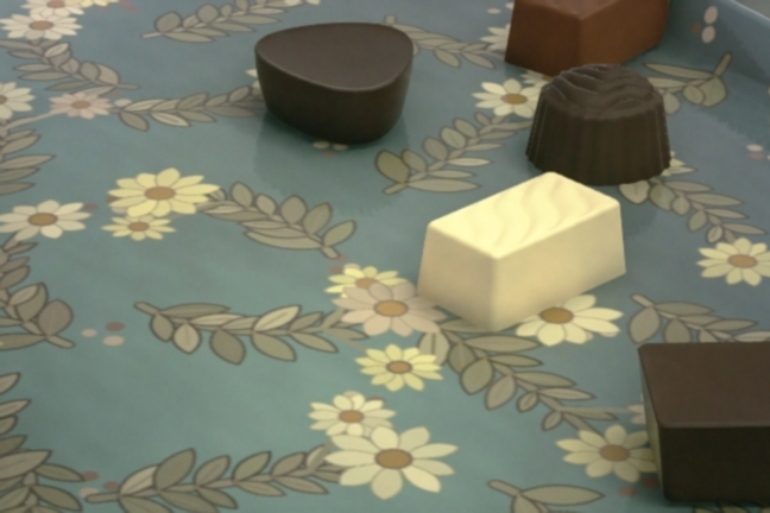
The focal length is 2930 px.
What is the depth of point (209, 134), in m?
0.591
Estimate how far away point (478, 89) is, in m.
0.616
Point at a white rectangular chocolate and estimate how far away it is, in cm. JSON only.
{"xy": [498, 247], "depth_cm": 51.9}
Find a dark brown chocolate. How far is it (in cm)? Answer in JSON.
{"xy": [308, 83], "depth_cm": 58.2}
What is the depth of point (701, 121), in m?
0.607
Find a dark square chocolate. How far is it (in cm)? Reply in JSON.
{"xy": [753, 439], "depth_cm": 46.6}
